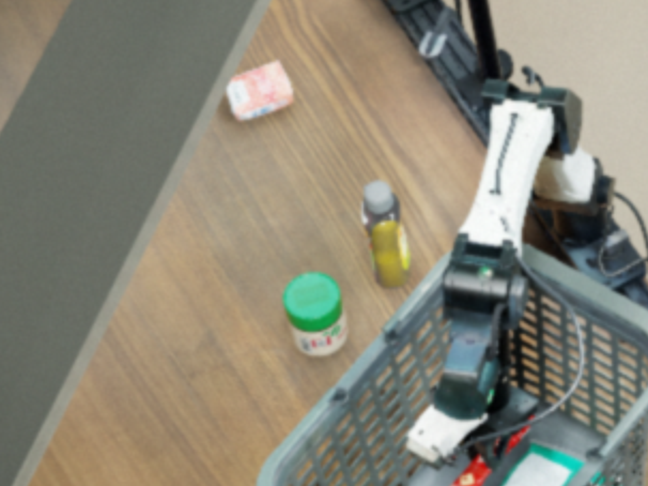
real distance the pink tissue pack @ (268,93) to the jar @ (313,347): 1.3 ft.
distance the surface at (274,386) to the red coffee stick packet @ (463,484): 1.3 ft.
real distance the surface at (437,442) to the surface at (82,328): 6.1 ft.
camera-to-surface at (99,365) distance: 14.9 ft.
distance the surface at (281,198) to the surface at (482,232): 2.2 ft.
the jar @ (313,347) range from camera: 14.7 ft.
